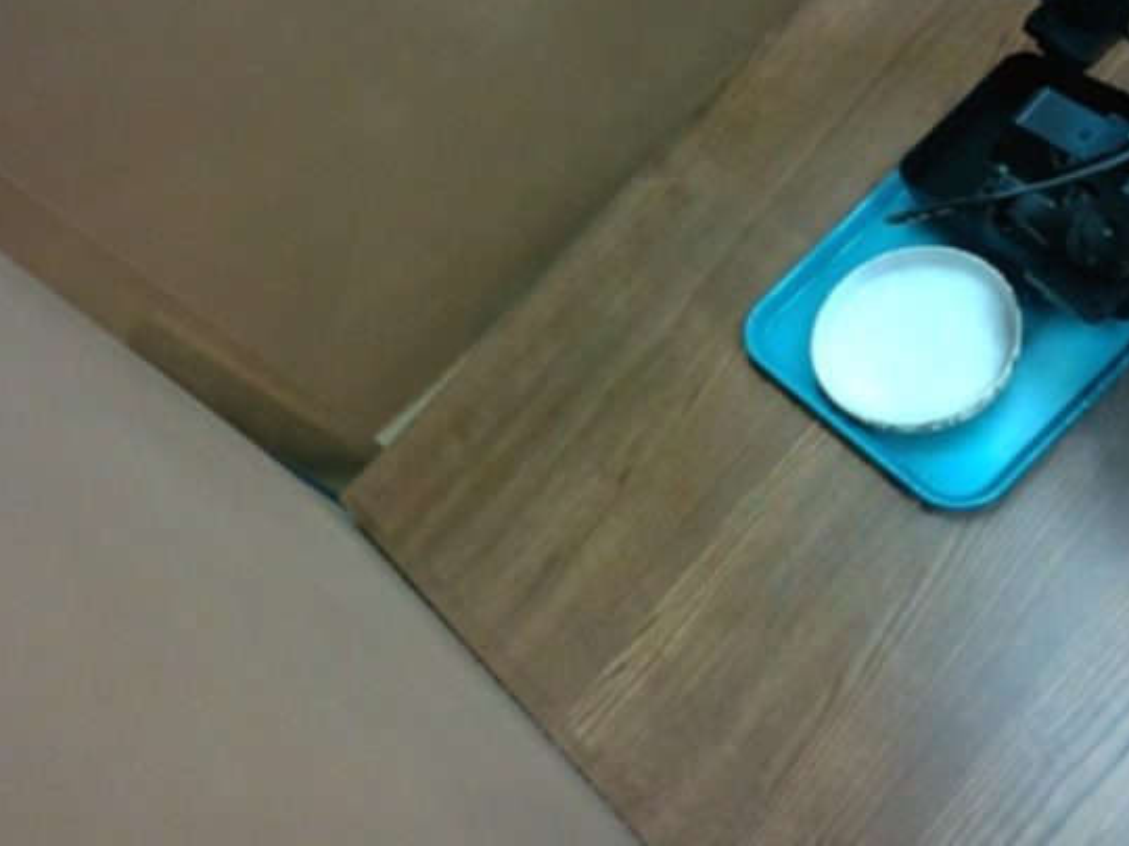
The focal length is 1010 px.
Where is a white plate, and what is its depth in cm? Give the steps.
Pixel: (885, 329)
Edge pixels: (813, 336), (1019, 336)
Apparent size = 1019 - 813 = 206 px
Actual size ≈ 18.2 cm
Depth = focal length · actual size / apparent size = 1010 · 18.2 / 206 = 89.2 cm
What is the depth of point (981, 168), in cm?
97.9
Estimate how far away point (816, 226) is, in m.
1.052
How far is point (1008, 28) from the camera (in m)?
1.090
